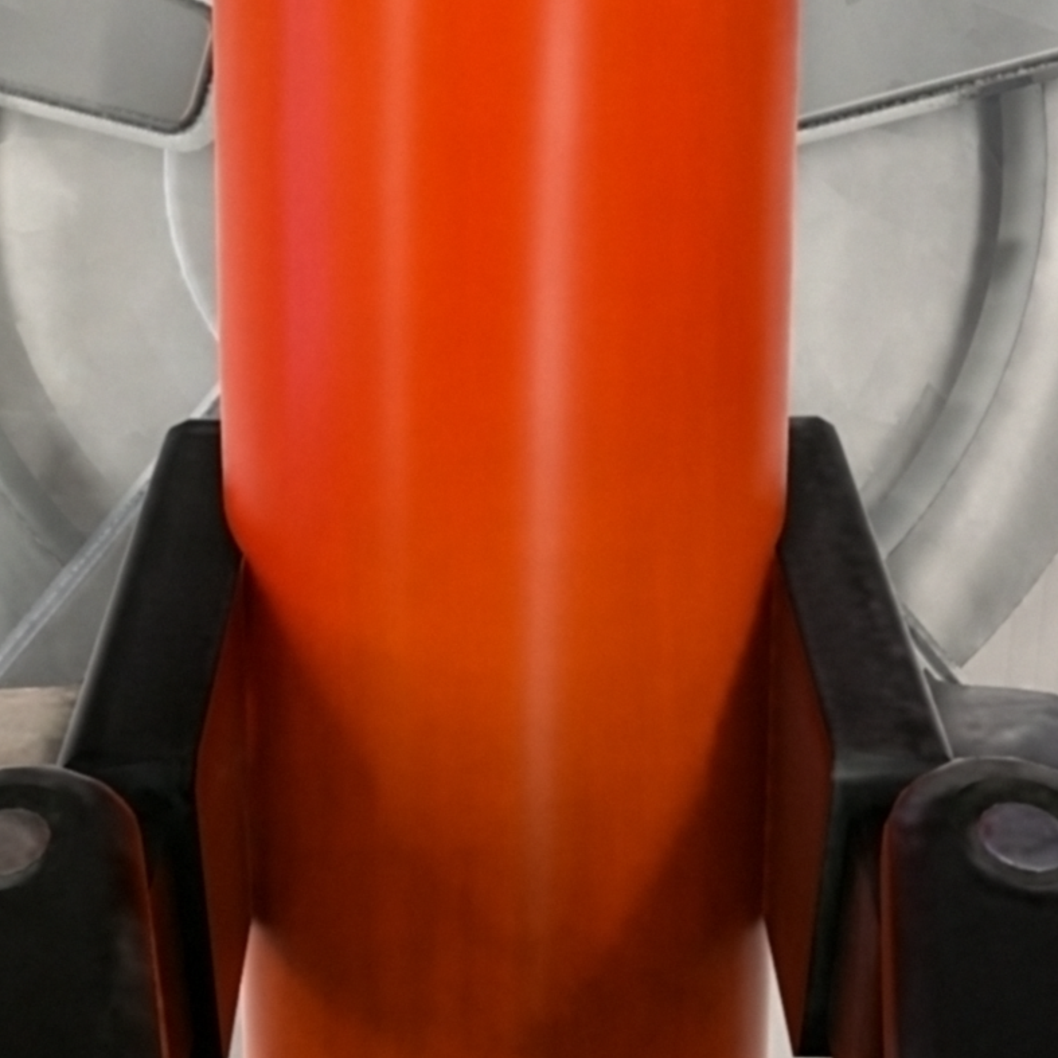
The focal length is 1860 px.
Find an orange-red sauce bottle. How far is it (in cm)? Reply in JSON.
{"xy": [584, 593], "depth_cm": 10.0}
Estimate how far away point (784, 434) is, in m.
0.109
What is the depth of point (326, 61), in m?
0.097
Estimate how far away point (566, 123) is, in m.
0.095
